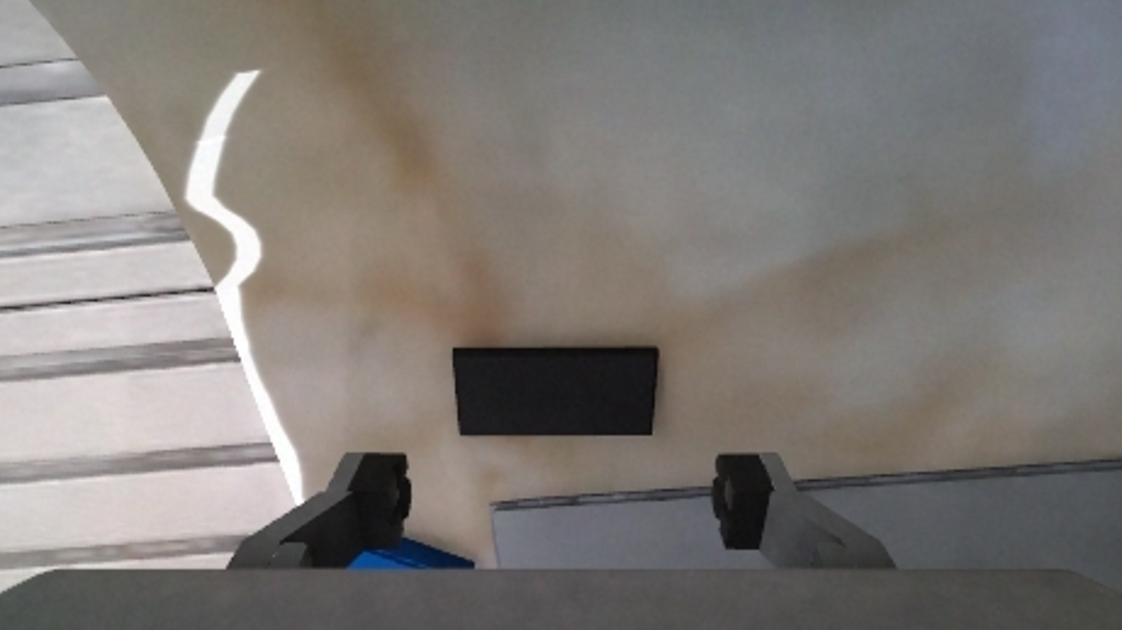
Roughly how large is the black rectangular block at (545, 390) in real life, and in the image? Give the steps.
Real size ~ 6.3 cm
Endpoints: (455, 390), (654, 390)
Apparent size = 654 - 455 = 199 px
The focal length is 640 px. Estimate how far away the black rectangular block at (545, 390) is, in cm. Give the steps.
Depth = focal length * real size / apparent size = 640 * 6.3 / 199 = 20.3 cm
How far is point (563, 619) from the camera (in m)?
0.102
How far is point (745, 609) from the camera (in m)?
0.104
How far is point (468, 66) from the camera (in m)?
0.153
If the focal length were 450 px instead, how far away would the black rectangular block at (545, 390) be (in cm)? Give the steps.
Depth = focal length * real size / apparent size = 450 * 6.3 / 199 = 14.2 cm
